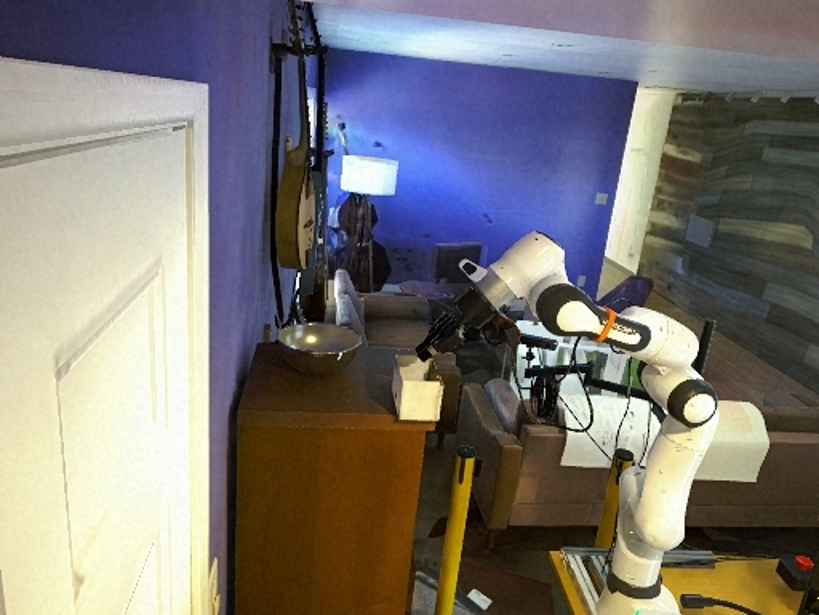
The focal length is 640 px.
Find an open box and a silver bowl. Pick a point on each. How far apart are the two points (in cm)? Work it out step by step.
Open box: pixel (413, 391), depth ≈ 127.7 cm
Silver bowl: pixel (328, 338), depth ≈ 157.5 cm
Difference in the image plane ≈ 22.6 cm
Depth difference = 157.5 − 127.7 = 29.8 cm
Straight-line distance = √(difference in the image plane² + depth difference²) = √(22.6² + 29.8²) = 37.4 cm
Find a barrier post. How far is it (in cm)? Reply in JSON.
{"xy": [459, 508], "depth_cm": 213.1}
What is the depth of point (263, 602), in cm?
142.1
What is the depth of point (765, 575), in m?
1.919
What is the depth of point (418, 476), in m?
1.365
